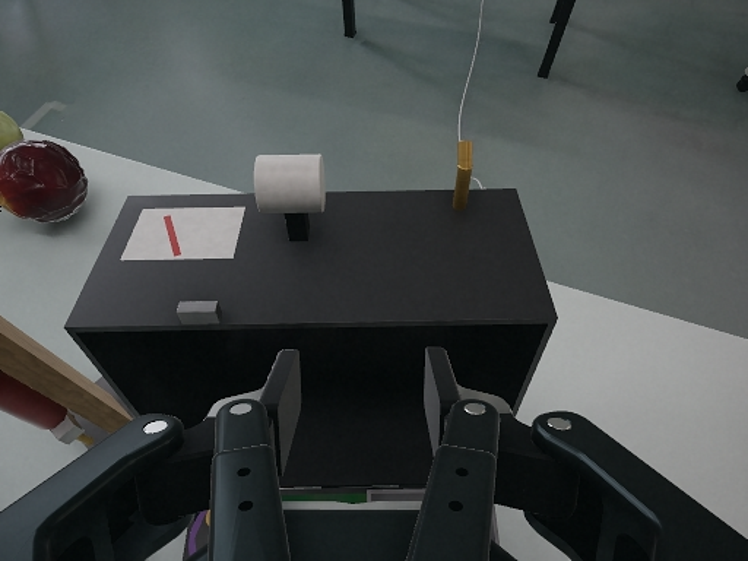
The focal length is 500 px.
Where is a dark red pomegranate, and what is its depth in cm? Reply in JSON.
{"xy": [60, 183], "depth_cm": 43.5}
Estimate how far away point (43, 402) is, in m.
0.294
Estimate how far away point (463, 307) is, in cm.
18.5
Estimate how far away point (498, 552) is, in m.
0.083
